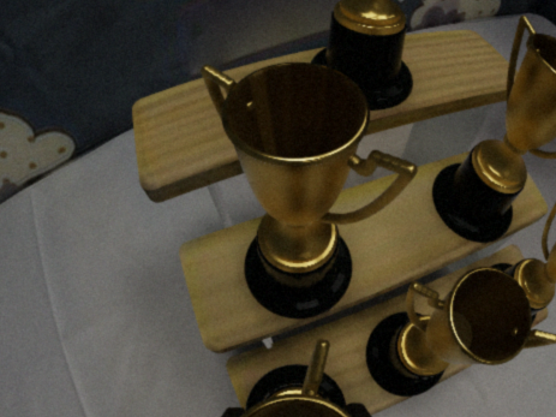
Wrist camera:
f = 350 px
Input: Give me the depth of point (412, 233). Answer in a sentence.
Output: As far as I can tell, point (412, 233) is 160 millimeters from the camera.
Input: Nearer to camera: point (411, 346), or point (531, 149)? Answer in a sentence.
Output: Of point (411, 346) and point (531, 149), the shallower in depth is point (531, 149).
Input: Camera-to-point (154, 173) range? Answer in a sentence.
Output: The distance from the camera to point (154, 173) comes out to 130 millimeters.
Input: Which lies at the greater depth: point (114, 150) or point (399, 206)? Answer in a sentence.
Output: As for point (114, 150) and point (399, 206), the farther away is point (114, 150).
